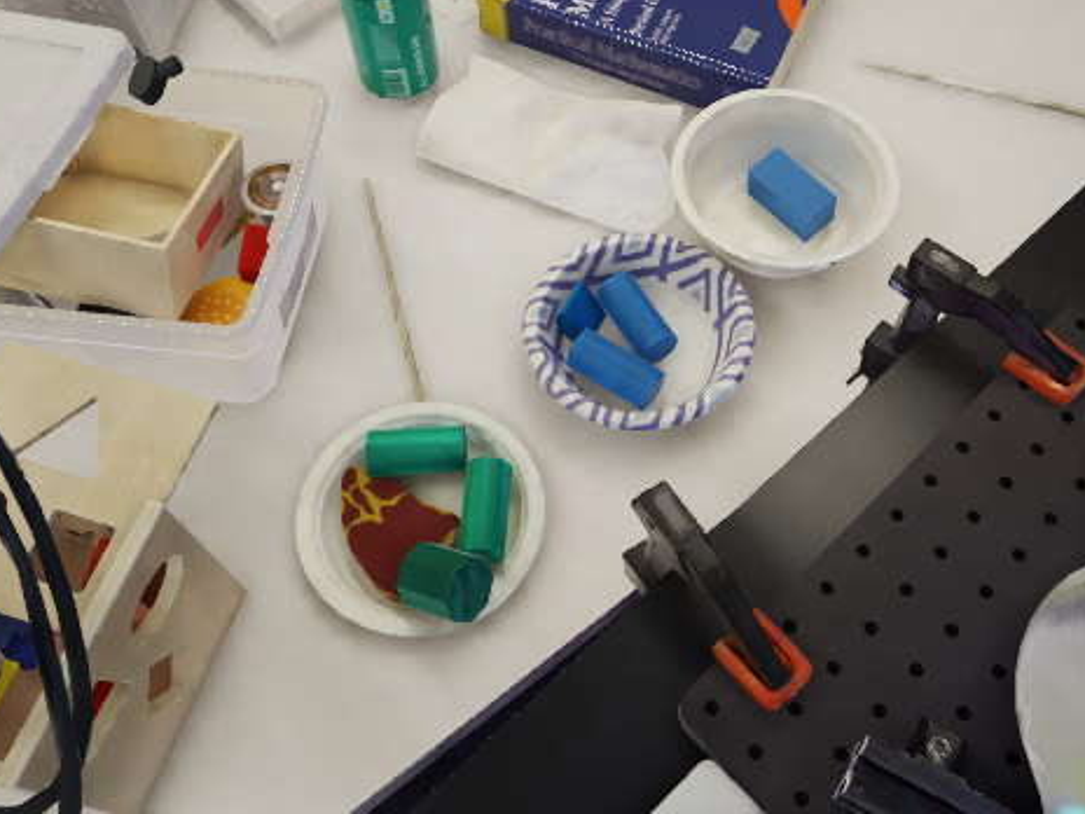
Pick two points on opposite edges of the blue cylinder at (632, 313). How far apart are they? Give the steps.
Physical span ≈ 6.5 cm
Endpoints: (608, 278), (664, 357)
Span in pixels = √((664 − 608)² + (357 − 278)²) = 97 px
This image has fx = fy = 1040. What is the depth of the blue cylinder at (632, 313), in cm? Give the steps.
Depth = focal length × physical span / span in pixels = 1040 × 6.5 / 97 = 69.7 cm
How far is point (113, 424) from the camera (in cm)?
53.9
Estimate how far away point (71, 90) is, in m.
0.648
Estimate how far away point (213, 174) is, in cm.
67.5
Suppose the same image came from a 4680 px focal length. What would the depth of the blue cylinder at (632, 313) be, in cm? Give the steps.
Depth = focal length × physical span / span in pixels = 4680 × 6.5 / 97 = 313.6 cm
